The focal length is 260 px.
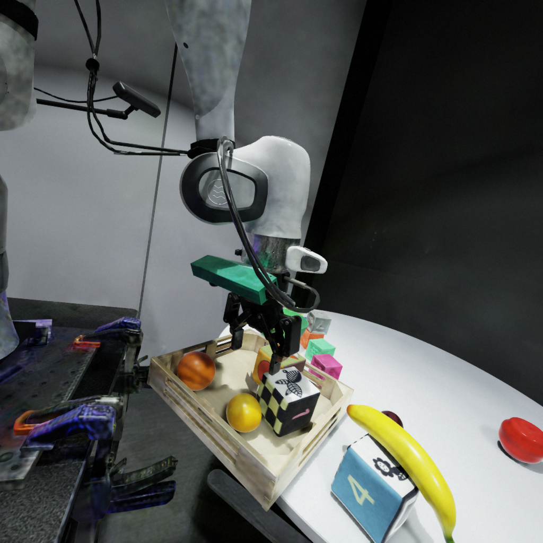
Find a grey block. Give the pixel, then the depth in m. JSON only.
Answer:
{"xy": [320, 324], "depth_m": 0.782}

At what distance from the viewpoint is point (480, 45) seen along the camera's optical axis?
1.141 m

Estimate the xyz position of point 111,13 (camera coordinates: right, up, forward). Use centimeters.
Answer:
(-65.5, 105.4, 106.8)

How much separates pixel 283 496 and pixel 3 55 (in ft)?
2.081

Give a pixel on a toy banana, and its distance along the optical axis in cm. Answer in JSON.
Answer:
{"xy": [366, 416], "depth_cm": 39.6}

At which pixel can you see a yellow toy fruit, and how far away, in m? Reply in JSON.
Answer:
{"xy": [237, 410], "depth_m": 0.418}

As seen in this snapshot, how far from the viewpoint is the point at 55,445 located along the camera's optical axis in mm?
297

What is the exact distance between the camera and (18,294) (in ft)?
3.899

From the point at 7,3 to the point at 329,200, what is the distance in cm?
172.9

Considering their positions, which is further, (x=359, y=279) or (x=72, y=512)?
(x=359, y=279)

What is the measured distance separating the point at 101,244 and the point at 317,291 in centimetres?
136.0

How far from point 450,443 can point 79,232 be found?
1541 mm

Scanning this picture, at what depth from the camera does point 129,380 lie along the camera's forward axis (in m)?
0.495

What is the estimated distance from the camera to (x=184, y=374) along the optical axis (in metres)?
0.474

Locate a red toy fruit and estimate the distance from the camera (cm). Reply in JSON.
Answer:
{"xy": [528, 441], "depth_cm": 50.9}

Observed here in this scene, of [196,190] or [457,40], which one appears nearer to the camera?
[196,190]

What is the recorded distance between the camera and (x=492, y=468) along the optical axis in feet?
1.626

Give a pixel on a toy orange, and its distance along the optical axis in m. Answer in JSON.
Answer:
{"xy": [198, 363], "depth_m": 0.483}

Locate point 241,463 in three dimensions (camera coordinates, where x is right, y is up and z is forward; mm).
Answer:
(-41, -260, 355)

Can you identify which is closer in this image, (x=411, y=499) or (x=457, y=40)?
(x=411, y=499)

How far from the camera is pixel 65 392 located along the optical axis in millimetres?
355

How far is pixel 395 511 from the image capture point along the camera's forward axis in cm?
30.7
